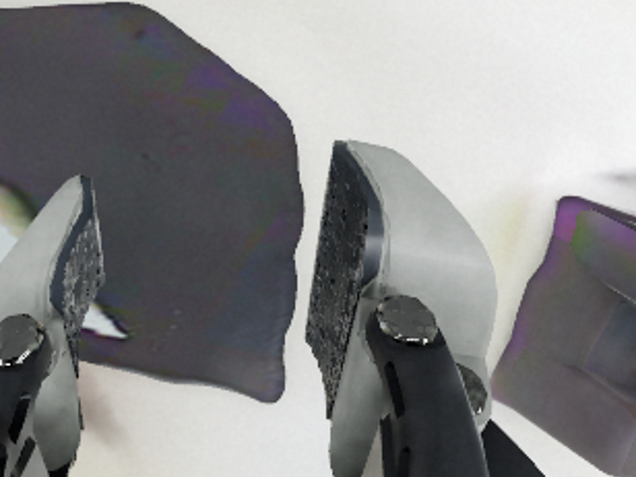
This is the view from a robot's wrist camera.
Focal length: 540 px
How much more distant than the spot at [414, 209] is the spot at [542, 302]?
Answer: Approx. 242 mm
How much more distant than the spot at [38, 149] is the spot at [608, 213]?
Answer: Approx. 51 mm
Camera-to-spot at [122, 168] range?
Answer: Approx. 268 mm
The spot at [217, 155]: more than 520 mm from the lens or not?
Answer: No
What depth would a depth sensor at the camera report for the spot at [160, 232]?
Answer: Approx. 284 mm
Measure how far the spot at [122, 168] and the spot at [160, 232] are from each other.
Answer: Approx. 39 mm
